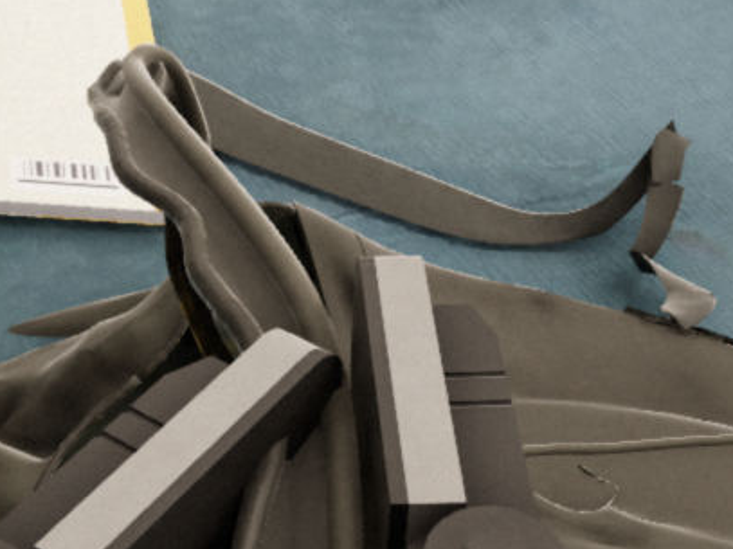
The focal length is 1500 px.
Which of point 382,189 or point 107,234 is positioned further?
point 382,189

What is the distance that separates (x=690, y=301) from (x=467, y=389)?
34.0 cm

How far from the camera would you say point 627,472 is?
0.41 metres

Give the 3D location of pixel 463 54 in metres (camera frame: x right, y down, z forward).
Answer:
(0.039, -0.088, 0.612)

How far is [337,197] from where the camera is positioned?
510mm

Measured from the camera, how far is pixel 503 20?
0.64 m

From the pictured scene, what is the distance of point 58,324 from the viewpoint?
0.42m

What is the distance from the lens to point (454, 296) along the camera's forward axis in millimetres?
437

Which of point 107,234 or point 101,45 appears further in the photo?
point 101,45

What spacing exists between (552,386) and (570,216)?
98mm

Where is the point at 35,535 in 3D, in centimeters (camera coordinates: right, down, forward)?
(-2.9, 2.3, 13.1)

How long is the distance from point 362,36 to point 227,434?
480 mm

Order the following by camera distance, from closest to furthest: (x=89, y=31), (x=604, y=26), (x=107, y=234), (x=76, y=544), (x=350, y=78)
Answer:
(x=76, y=544) < (x=107, y=234) < (x=89, y=31) < (x=350, y=78) < (x=604, y=26)

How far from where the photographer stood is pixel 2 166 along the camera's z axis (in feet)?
1.52

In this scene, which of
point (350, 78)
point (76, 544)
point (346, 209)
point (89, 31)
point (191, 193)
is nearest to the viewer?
point (76, 544)

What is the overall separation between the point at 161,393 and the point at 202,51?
43.2 centimetres

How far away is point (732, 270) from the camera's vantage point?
21.02 inches

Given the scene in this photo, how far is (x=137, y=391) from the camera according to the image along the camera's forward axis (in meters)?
0.41

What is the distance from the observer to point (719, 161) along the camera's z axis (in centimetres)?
59.3

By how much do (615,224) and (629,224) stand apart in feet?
0.07

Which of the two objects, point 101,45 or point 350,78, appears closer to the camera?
point 101,45

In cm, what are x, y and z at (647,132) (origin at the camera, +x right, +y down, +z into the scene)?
(10.9, -5.6, 59.8)

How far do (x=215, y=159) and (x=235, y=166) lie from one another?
1.052 feet
